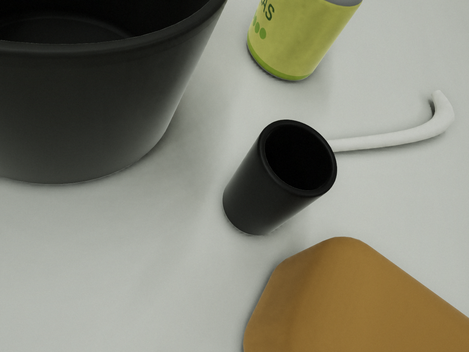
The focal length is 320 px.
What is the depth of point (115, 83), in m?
0.070
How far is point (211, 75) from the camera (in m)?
0.163
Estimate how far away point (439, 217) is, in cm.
17.4
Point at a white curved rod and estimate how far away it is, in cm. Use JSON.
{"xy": [441, 110], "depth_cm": 20.5}
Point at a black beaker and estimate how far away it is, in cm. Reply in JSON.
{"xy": [281, 192], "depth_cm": 9.9}
